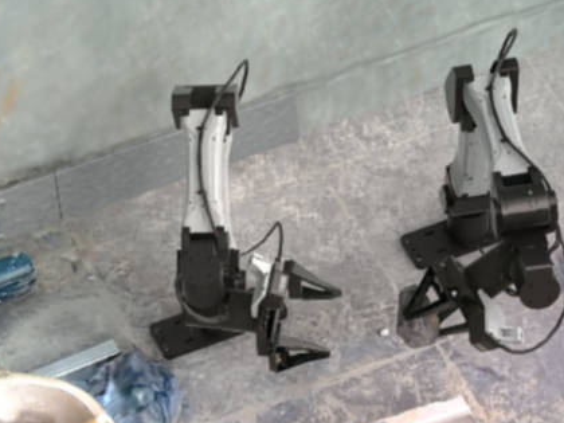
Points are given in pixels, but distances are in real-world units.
dist the spot at (347, 128) to the spot at (528, 20)? 0.34m
From where this photo was taken, how far away is the spot at (488, 94)? 4.43m
What's the length of the vector from the spot at (94, 132) to the spot at (321, 403)? 0.56m
What's the camera depth reading for the spot at (347, 128)? 5.03m
